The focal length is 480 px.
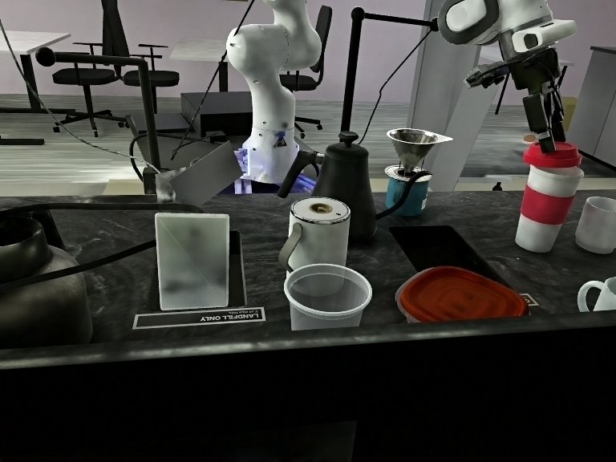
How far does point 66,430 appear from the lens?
1.632 feet

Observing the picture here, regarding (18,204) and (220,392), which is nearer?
(220,392)

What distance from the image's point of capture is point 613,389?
2.006 ft

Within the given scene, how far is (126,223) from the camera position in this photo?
36.51 inches

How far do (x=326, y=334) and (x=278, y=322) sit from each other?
17.8 centimetres

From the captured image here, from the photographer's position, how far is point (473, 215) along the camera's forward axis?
105.7cm

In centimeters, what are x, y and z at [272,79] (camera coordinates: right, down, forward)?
(-8.6, -36.6, 115.0)

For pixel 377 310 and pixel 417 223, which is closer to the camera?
pixel 377 310

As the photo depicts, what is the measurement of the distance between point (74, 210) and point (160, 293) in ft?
2.04

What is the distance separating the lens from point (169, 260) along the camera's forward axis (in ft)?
1.42

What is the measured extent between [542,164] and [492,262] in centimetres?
19.4

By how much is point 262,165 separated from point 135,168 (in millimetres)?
724

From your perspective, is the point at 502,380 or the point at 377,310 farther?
the point at 377,310

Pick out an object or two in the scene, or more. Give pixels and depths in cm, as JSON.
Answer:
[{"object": "white cylindrical container", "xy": [307, 250], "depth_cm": 71.1}, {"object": "white tall cup", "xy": [546, 193], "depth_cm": 86.2}, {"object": "small red lid", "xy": [565, 157], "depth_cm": 83.1}, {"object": "black kettle", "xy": [338, 183], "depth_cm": 86.8}]

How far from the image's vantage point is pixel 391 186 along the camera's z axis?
1.01 m

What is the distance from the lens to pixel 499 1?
2.640 ft

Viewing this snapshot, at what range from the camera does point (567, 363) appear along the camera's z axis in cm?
58.3

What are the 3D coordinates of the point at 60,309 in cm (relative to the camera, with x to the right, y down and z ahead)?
(-27.9, 8.8, 53.9)
